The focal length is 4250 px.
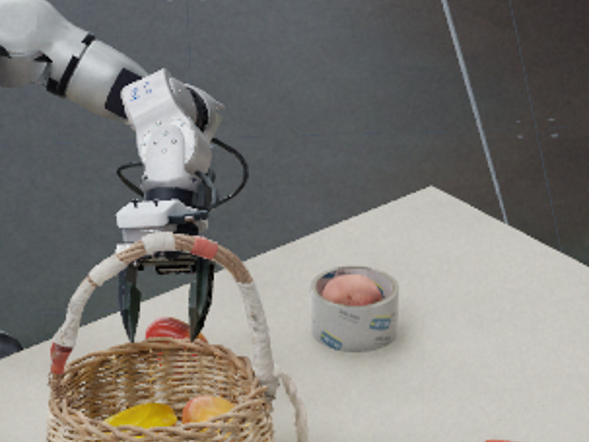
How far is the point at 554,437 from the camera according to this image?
3951 mm

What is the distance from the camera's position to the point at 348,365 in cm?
407.4

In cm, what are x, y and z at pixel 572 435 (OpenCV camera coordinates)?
(25.9, 19.9, 395.4)

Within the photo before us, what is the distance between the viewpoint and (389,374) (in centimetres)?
405.6

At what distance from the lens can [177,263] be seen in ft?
12.788

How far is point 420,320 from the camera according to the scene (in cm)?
414.8

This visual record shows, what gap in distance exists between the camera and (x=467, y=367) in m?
4.067

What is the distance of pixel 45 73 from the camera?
4135 millimetres

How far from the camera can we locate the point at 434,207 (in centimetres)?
435.4

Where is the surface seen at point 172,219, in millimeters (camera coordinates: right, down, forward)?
(-110, -2, 3819)

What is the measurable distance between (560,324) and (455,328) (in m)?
0.103

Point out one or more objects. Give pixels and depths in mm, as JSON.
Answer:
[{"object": "pink peach", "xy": [350, 285], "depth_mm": 4095}, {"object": "tape roll", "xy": [364, 337], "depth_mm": 4087}]
